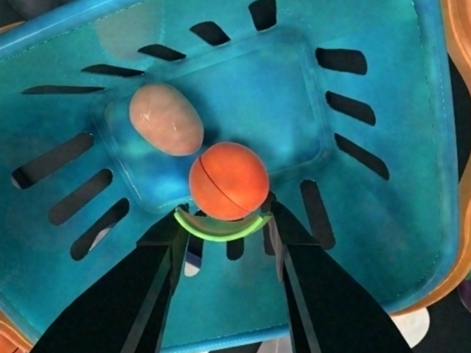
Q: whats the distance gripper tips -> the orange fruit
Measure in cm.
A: About 8.5 cm from the orange fruit.
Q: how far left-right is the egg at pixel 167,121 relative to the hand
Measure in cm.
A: Just about 4.6 cm to the left.
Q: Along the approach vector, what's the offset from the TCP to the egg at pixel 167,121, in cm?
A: It's 9.1 cm.
